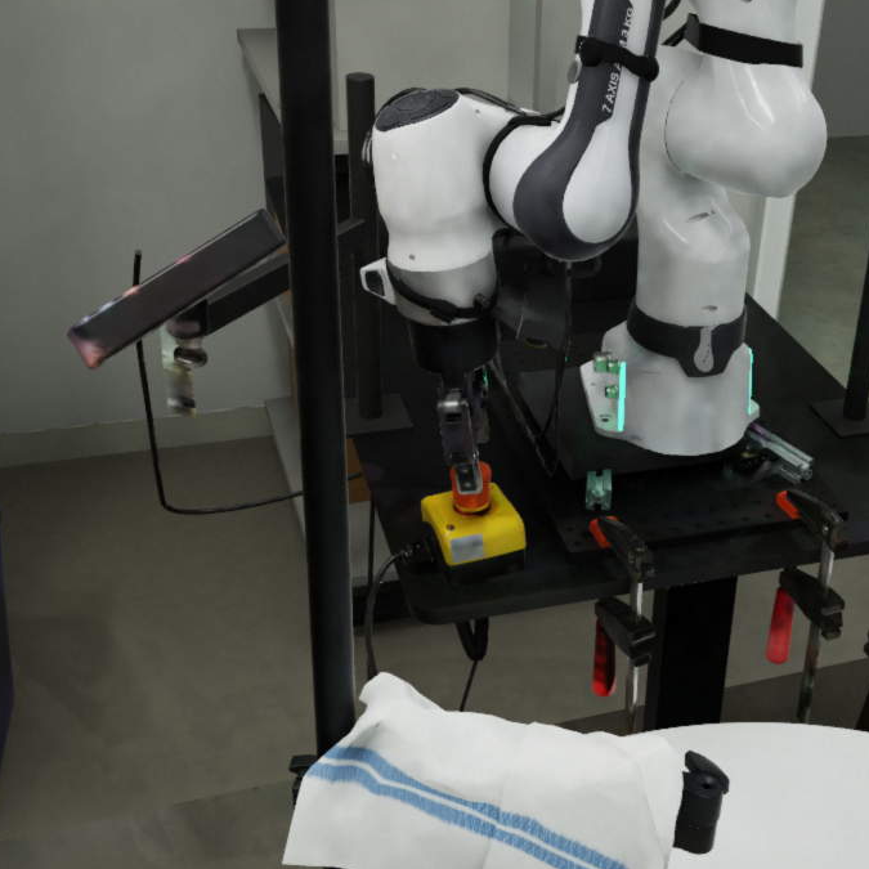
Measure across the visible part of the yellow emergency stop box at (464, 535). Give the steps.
Real size ≈ 11.7 cm
Edges: (400, 551), (523, 522)
Size in the image = √((523 − 400)² + (551 − 522)²) = 126 px
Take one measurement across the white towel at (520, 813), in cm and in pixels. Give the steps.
Real size ≈ 24.3 cm
Edges: (315, 763), (670, 851)
Size in the image = √((670 − 315)² + (851 − 763)²) = 366 px
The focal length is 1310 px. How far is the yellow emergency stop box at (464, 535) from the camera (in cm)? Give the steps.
Depth = focal length × real size / size in the image = 1310 × 11.7 / 126 = 121.6 cm
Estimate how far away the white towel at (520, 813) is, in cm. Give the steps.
Depth = focal length × real size / size in the image = 1310 × 24.3 / 366 = 87.0 cm
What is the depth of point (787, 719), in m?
2.332
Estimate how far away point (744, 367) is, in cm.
136.9
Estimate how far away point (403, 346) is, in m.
1.633
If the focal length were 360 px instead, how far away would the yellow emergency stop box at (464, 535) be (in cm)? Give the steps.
Depth = focal length × real size / size in the image = 360 × 11.7 / 126 = 33.4 cm
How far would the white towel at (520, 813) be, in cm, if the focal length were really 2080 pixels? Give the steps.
Depth = focal length × real size / size in the image = 2080 × 24.3 / 366 = 138.1 cm
